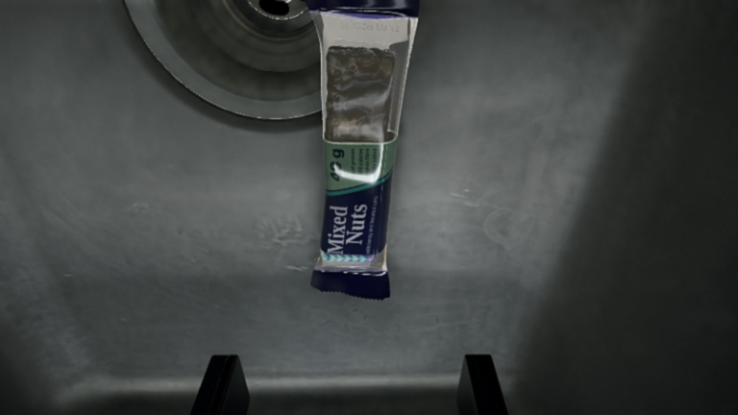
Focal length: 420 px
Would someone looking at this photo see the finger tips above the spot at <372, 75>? no
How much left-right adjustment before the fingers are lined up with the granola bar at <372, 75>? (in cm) 0.6 right
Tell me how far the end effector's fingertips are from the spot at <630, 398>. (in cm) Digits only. 16.3
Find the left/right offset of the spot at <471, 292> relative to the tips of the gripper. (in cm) 6.9 right
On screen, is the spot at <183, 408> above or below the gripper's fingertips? below
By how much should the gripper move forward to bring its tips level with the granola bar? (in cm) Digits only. 9.7
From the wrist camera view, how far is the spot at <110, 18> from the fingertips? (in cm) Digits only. 16.7
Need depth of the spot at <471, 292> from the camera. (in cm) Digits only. 26.4
